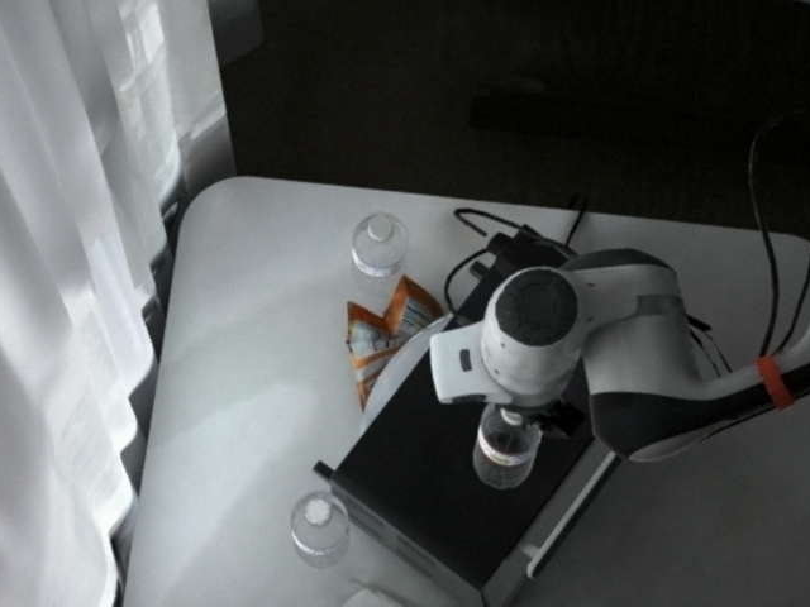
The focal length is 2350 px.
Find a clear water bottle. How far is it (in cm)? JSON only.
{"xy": [381, 276], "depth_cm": 266.6}
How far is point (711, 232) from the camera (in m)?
2.787
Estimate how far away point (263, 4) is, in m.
3.678
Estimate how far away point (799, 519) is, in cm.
268.6
